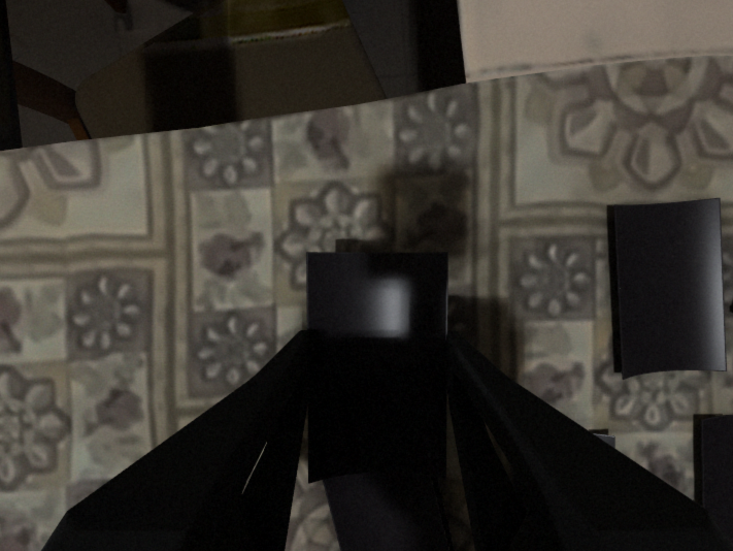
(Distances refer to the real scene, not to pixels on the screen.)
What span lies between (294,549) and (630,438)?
17.3 cm

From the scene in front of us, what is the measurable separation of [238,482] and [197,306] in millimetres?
118

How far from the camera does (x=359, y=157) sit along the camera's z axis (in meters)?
0.165

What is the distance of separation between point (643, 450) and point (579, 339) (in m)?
0.064

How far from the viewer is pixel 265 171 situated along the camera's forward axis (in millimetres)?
164

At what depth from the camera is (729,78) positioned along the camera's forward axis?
163 millimetres

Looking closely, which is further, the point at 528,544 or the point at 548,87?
the point at 548,87

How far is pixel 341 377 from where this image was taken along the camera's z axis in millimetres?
125

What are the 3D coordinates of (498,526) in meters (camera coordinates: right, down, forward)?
(0.034, 0.064, 0.089)

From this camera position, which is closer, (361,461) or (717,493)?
(361,461)

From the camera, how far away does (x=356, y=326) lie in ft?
0.410

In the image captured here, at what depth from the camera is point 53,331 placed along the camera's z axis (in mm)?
162

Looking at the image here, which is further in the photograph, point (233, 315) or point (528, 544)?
point (233, 315)

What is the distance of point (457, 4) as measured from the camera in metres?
0.169

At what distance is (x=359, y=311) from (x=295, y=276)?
5.4 centimetres

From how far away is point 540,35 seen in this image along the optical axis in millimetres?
169

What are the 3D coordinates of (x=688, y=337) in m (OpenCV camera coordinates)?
(0.155, 0.030, 0.166)
